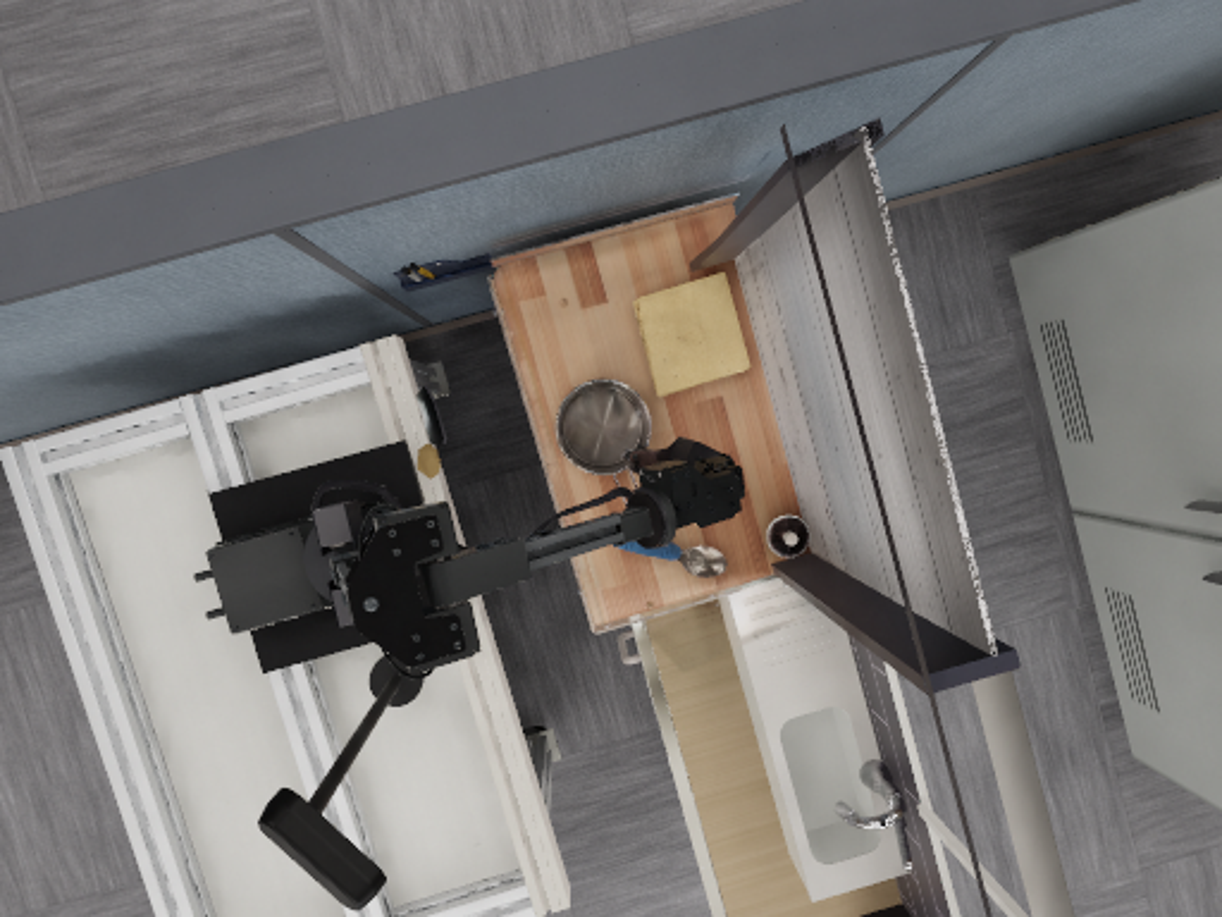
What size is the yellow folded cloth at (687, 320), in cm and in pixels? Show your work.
Real span ≈ 10.4 cm
Opposite edges: (678, 286), (704, 382)
Apparent span = √((704 - 678)² + (382 - 286)²) = 99 px
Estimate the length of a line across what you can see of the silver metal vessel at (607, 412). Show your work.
Real span ≈ 10.2 cm
Opposite edges: (590, 472), (617, 379)
Apparent span = √((617 - 590)² + (472 - 379)²) = 97 px
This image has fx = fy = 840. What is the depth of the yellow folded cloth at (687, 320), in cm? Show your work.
Distance from the camera = focal length · real span / apparent span = 840 · 10.4 / 99 = 88.2 cm
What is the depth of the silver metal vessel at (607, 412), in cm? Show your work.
Distance from the camera = focal length · real span / apparent span = 840 · 10.2 / 97 = 88.3 cm
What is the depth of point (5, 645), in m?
1.411
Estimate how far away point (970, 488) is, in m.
1.475
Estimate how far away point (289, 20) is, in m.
1.382
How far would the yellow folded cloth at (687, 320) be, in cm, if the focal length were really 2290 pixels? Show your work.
Distance from the camera = focal length · real span / apparent span = 2290 · 10.4 / 99 = 240.6 cm
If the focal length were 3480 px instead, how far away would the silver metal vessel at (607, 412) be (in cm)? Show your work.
Distance from the camera = focal length · real span / apparent span = 3480 · 10.2 / 97 = 365.9 cm
